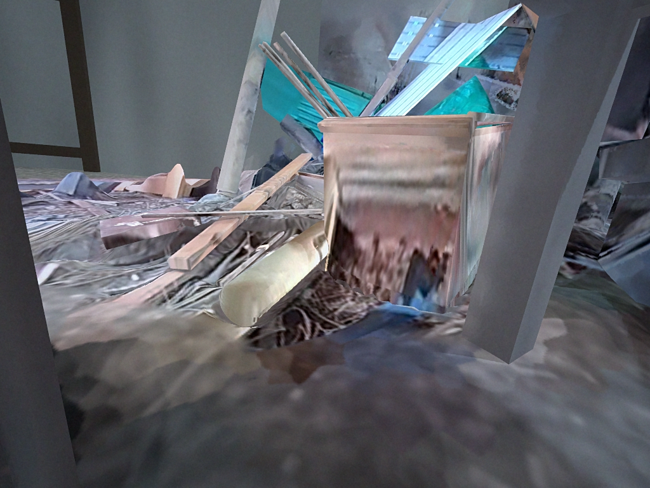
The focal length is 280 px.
Which is the closer of the two, the pale cream cylinder at pixel (244,309) or the long thin stick at pixel (322,107)?

pale cream cylinder

Could you tell me how far apart the pale cream cylinder at pixel (244,309) and the long thin rod at pixel (151,215) really are (millimeters)? Digits only.

248

The surface at (638,201) and the surface at (190,226): how much farther off is the second one (millimeters)? Digits only.

125

Estimate the camera's range to the long thin rod at pixel (151,215). Report lengths in millimeters. Digits only.

405

With the surface at (393,188) as zero, what's the depth of the surface at (232,216) (millimeters)? Digits only.

133

How far is the long thin stick at pixel (322,107) located from the long wooden batten at pixel (205,237) (millimeters)? Digits only.

229

depth of the long wooden batten at pixel (205,237)
Report lengths in millimeters. Digits only.

379

